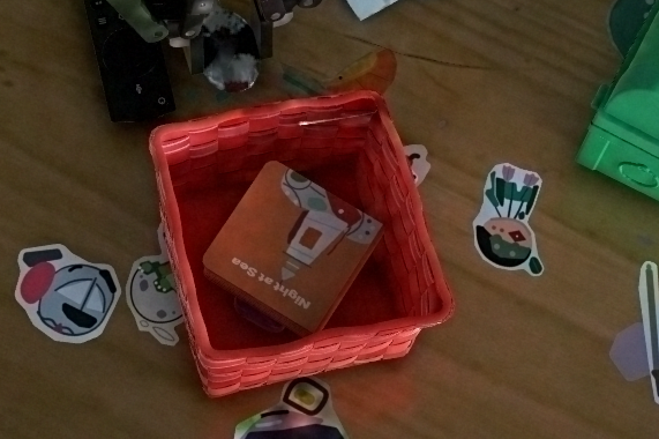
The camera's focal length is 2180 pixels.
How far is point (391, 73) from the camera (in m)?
1.23
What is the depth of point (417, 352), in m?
1.16
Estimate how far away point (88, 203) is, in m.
1.19
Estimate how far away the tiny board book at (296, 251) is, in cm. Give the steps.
Physical size ≈ 7.3 cm
Edges: (232, 212), (350, 285)
Size in pixels = √((350 - 232)² + (285 - 212)²) = 139 px
Depth = focal length · physical size / size in pixels = 2180 · 7.3 / 139 = 114.5 cm
